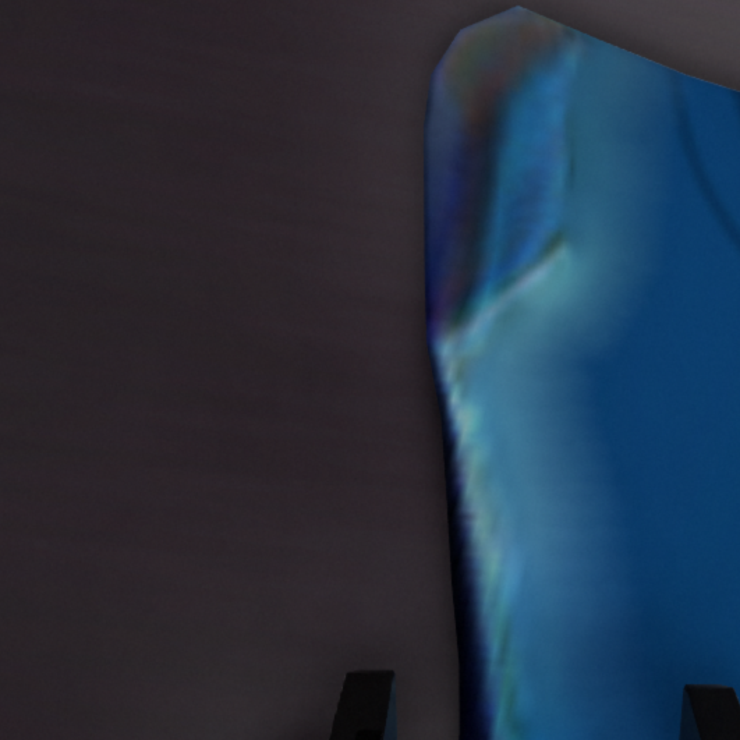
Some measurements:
distance from camera to point 206,354?
~0.205 metres
Find the distance between point 206,442 and the camera.
~0.203 metres
Work out how far point 354,569 is from the camera's viewpoint.
~0.203 metres
Depth to point 697,456, please.
~0.200 metres
distance camera point 56,527
~0.200 metres
Compute the depth of point 2,358 in camera coordinates.
~0.203 metres
Estimate depth: point 52,524.
~0.200 metres
